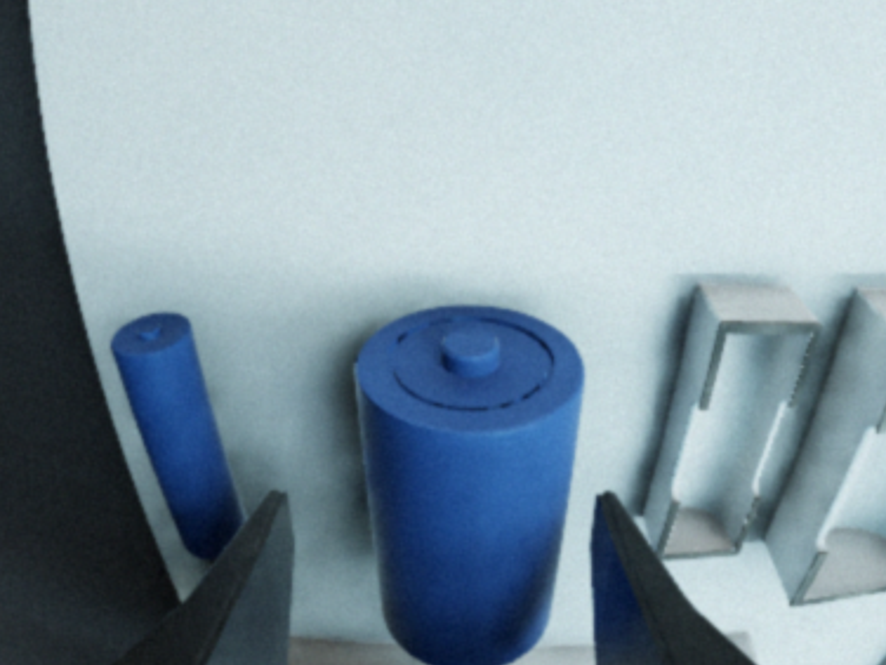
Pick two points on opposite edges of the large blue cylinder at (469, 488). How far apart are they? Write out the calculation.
Real size ≈ 3.0 cm
Edge pixels: (367, 488), (569, 488)
Apparent size = 569 - 367 = 202 px
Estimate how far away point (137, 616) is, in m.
0.167
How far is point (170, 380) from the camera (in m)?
0.103
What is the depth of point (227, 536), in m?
0.120
